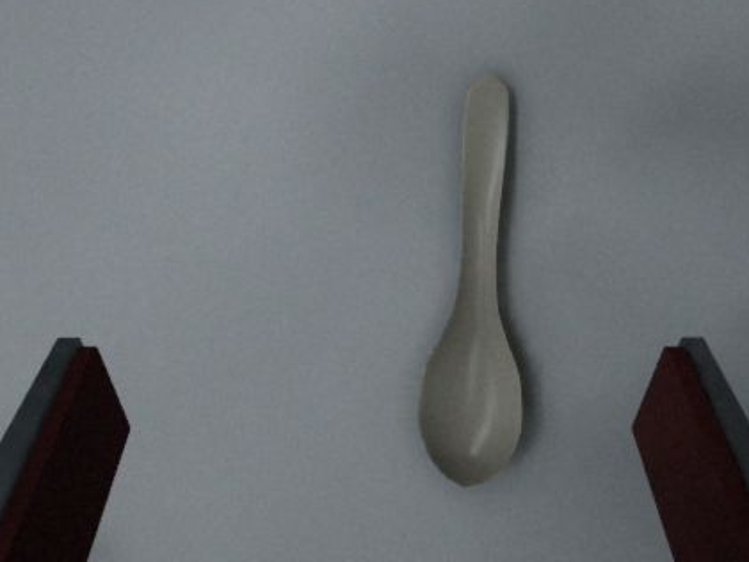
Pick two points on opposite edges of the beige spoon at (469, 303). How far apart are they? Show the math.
True size ≈ 14.0 cm
Endpoints: (469, 84), (469, 485)
Size in the image = 485 - 84 = 401 px
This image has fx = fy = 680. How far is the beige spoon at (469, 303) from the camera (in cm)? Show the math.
Distance from the camera = focal length × true size / size in the image = 680 × 14.0 / 401 = 23.7 cm
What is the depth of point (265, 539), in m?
0.295
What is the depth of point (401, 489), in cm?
27.0
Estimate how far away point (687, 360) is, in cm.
10.8
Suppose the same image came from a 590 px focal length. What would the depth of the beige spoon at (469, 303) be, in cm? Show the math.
Distance from the camera = focal length × true size / size in the image = 590 × 14.0 / 401 = 20.6 cm
